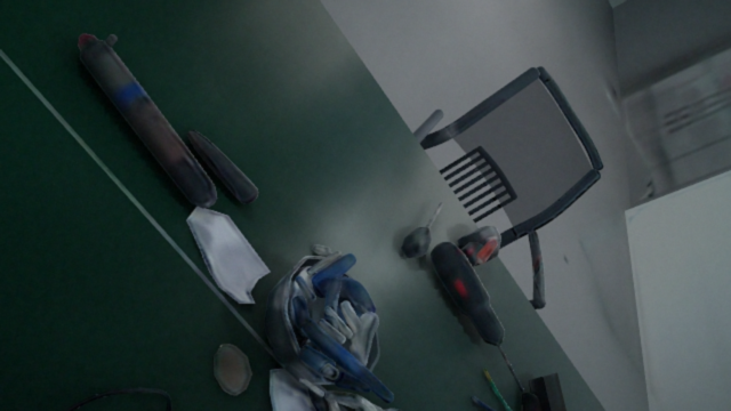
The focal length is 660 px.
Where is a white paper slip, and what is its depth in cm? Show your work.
Pixel: (247, 265)
Opposite edges: (193, 211), (252, 289)
Size in the image = sqrt((252 - 193)^2 + (289 - 211)^2) = 98 px
Real size: about 10.3 cm
Distance from the camera = focal length * real size / size in the image = 660 * 10.3 / 98 = 69.4 cm
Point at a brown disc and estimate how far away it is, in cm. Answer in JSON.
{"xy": [230, 362], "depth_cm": 63.6}
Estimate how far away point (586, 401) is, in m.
1.347
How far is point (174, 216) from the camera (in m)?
0.655
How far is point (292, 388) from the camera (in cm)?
68.1
